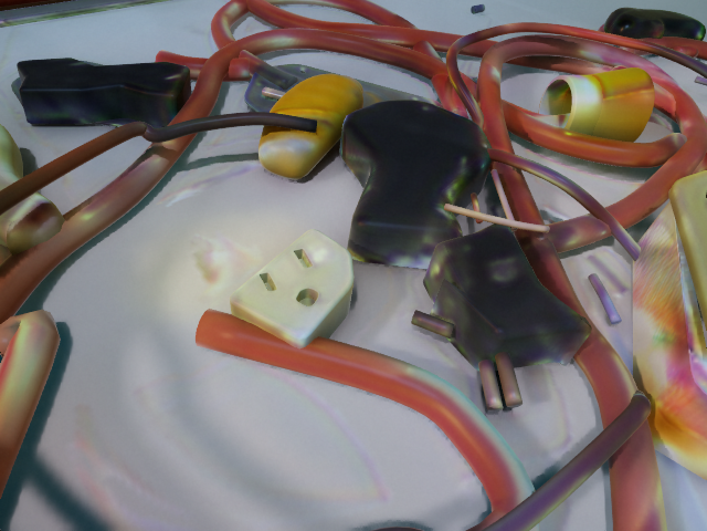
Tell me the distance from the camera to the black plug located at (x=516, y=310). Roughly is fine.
12 centimeters
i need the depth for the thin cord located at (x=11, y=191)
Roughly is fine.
12 centimeters
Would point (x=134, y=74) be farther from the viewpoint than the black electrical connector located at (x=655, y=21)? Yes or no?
no
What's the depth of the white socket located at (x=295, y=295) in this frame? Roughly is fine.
12 centimeters
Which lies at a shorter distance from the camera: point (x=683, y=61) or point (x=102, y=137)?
point (x=102, y=137)
